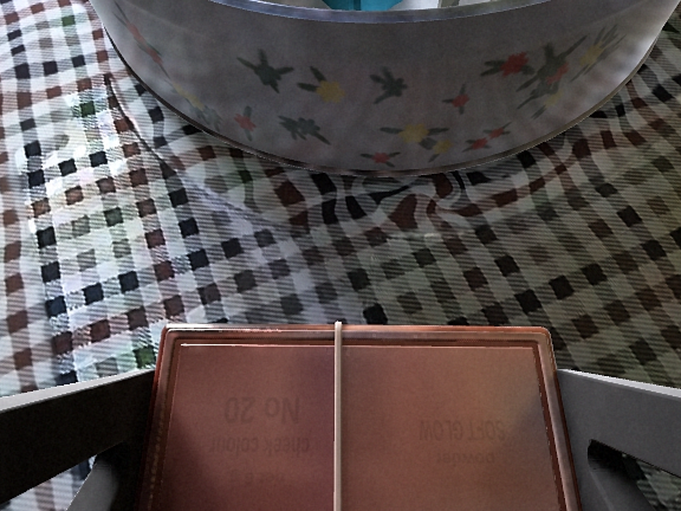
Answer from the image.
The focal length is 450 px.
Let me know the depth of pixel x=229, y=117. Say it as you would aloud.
Seventeen centimetres
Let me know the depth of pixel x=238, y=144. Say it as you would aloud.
Eighteen centimetres
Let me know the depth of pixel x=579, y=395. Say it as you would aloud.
Eight centimetres
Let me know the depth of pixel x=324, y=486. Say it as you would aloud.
Eight centimetres
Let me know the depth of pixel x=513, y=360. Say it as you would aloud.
Eight centimetres
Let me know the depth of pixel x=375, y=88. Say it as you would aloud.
Fourteen centimetres
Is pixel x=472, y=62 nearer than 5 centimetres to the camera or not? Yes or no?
No
